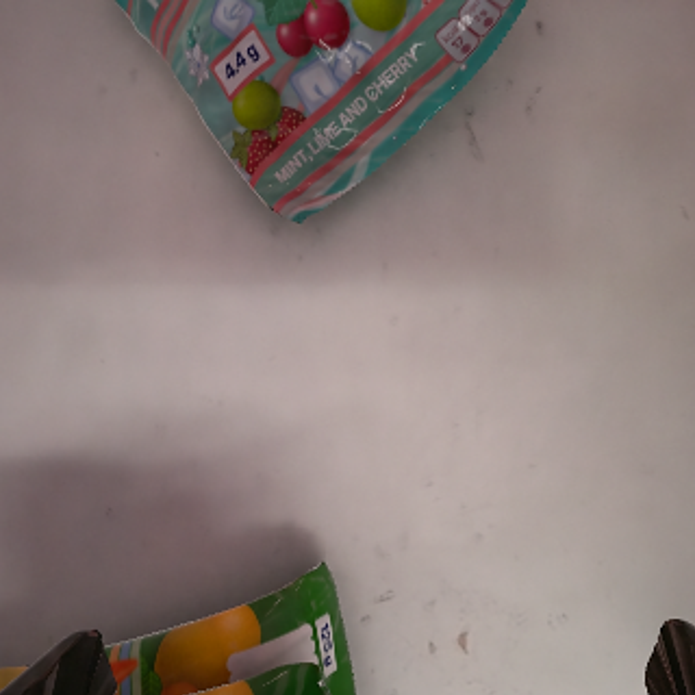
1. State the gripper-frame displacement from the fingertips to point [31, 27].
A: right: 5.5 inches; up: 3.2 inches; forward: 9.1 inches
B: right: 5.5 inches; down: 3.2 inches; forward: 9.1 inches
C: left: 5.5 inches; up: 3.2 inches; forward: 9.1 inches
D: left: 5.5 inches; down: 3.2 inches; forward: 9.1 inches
C: left: 5.5 inches; up: 3.2 inches; forward: 9.1 inches
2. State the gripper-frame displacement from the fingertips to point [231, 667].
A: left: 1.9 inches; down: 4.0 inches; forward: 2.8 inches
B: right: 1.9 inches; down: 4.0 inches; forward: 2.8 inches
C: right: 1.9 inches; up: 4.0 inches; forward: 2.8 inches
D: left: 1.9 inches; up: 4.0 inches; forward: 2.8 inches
A: left: 1.9 inches; down: 4.0 inches; forward: 2.8 inches
